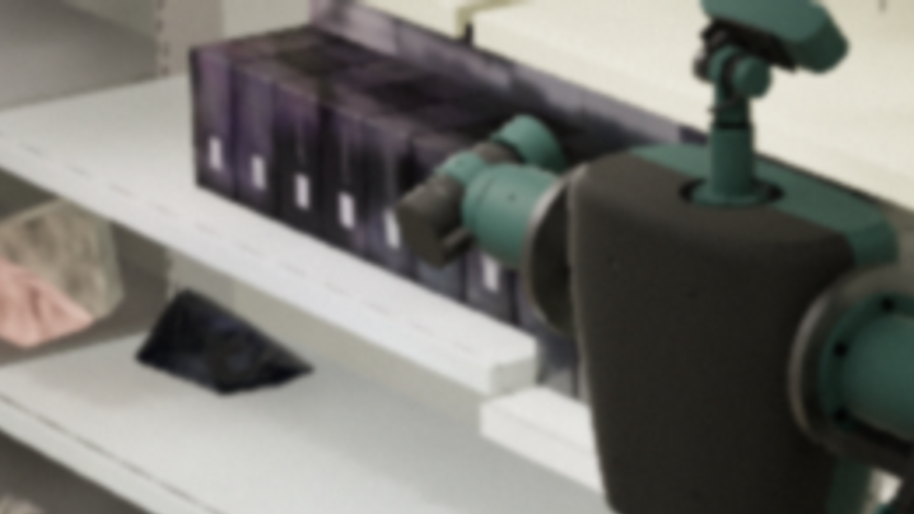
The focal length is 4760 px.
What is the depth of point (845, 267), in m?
3.954
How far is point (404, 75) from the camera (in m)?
5.629
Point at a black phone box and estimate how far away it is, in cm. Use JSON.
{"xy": [393, 169], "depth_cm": 543.5}
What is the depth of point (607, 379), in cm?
414.0
